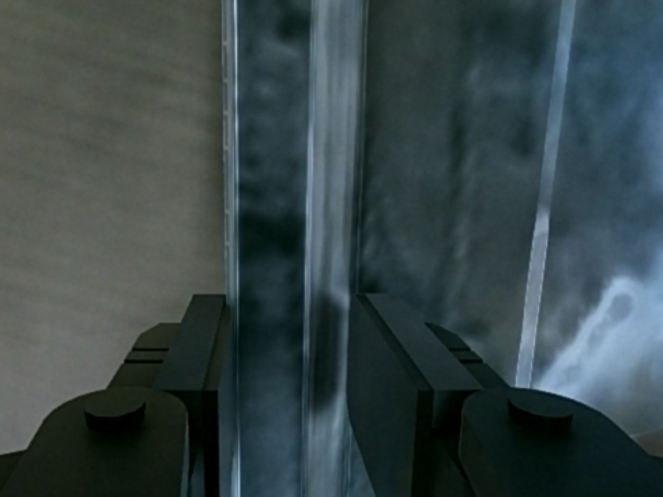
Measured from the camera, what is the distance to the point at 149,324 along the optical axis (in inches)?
4.42

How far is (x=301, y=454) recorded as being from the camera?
81mm

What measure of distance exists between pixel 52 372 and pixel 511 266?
0.305 feet

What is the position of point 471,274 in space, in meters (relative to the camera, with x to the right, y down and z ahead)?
(0.024, 0.005, 0.100)

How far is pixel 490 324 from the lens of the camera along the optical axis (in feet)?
0.339

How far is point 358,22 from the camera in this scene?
0.083 meters

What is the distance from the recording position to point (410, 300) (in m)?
0.098

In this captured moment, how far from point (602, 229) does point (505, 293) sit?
0.068ft

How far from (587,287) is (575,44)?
0.043m

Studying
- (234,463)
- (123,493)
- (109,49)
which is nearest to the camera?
(123,493)

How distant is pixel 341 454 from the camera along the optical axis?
9.8 centimetres

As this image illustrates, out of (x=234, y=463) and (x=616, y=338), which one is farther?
(x=616, y=338)

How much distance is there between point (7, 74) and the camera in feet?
0.317

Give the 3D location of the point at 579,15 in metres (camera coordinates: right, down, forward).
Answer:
(0.039, -0.037, 0.095)

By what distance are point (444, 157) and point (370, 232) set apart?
17 millimetres

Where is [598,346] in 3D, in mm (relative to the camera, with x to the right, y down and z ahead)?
(50, 19, 111)

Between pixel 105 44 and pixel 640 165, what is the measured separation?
9.9cm

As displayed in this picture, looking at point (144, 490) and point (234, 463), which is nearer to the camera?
point (144, 490)

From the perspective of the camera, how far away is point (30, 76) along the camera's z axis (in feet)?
0.320

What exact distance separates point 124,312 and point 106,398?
0.232 feet

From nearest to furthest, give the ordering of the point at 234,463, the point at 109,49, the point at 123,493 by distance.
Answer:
the point at 123,493 → the point at 234,463 → the point at 109,49

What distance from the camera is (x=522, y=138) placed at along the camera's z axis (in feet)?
0.318
